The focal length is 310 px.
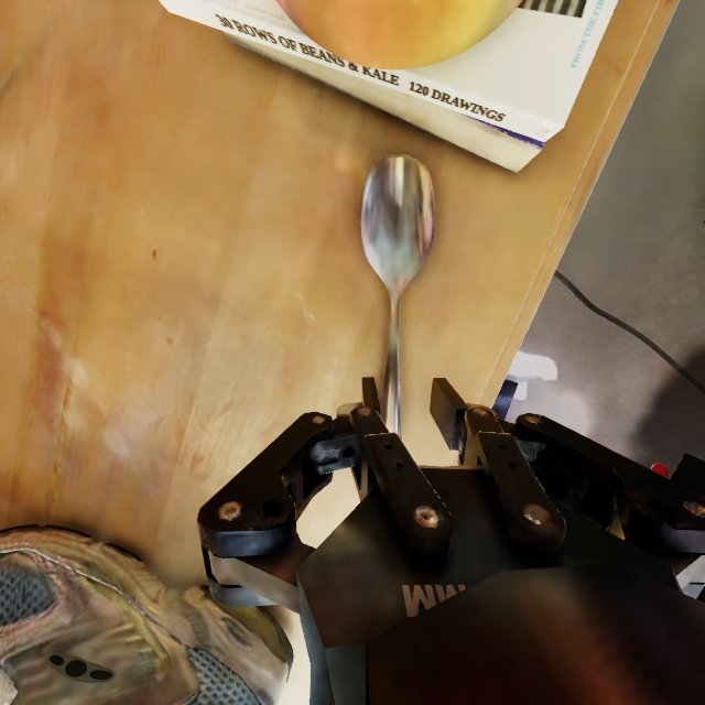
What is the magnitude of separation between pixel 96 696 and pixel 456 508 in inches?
9.51

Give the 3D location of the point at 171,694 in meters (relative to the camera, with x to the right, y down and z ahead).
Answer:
(-0.101, 0.191, 0.174)

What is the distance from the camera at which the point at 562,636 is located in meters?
0.034

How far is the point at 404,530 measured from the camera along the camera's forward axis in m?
0.069

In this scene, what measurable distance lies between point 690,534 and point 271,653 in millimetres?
255

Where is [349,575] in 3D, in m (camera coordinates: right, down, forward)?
(-0.001, 0.047, 0.065)

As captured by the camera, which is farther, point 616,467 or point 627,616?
point 616,467

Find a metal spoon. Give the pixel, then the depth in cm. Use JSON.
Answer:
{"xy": [409, 236], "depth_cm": 17.5}

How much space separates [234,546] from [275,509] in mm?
12

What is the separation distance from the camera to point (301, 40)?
125 millimetres

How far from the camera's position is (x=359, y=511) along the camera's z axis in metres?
0.082

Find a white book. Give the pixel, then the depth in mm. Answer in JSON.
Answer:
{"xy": [529, 98], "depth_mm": 123}

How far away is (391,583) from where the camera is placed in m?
0.063

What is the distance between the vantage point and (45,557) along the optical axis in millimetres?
203

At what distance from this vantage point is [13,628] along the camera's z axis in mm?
181

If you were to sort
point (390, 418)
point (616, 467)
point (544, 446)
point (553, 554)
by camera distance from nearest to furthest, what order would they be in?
point (553, 554)
point (616, 467)
point (544, 446)
point (390, 418)

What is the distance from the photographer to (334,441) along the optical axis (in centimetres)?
11.7

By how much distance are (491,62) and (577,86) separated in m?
0.035

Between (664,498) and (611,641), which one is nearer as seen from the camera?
(611,641)
